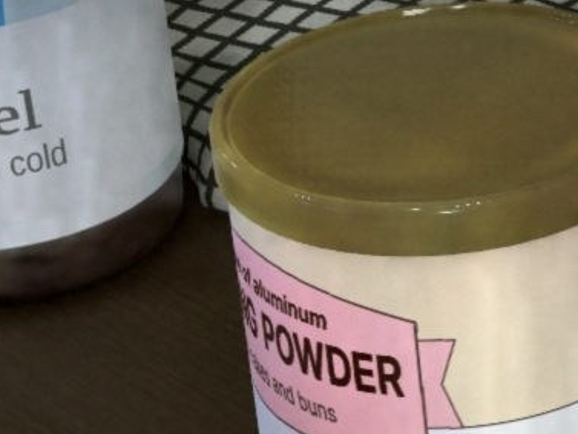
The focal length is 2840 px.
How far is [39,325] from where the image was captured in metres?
0.583

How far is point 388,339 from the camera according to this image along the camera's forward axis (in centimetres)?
40.8

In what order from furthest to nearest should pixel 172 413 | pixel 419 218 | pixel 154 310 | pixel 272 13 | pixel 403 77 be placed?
pixel 272 13
pixel 154 310
pixel 172 413
pixel 403 77
pixel 419 218

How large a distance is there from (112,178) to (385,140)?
176 millimetres

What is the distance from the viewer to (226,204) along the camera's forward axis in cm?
61.3

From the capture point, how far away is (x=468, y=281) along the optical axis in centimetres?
40.2

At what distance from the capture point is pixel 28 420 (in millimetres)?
551

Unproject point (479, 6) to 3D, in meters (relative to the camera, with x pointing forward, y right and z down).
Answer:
(0.452, 0.030, -0.033)

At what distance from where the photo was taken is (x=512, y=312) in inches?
15.95

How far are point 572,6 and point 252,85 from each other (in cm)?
23.4

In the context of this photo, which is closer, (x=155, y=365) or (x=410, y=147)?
(x=410, y=147)

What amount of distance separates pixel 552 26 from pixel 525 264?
0.185 feet

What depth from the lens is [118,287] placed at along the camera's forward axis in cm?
59.4

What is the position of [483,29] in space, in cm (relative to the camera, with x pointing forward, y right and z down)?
(44.6, 3.1, -2.9)

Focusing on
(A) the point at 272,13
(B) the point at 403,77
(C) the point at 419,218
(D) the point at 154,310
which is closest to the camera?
(C) the point at 419,218

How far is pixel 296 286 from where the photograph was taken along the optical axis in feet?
1.354

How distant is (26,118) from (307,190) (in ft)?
0.568

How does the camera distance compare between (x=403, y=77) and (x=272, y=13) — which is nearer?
(x=403, y=77)

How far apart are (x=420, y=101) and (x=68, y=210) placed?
16.9cm

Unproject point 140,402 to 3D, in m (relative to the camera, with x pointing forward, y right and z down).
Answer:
(0.553, -0.029, 0.036)

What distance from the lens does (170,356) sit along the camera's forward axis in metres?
0.567

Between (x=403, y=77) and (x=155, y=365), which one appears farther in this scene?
(x=155, y=365)
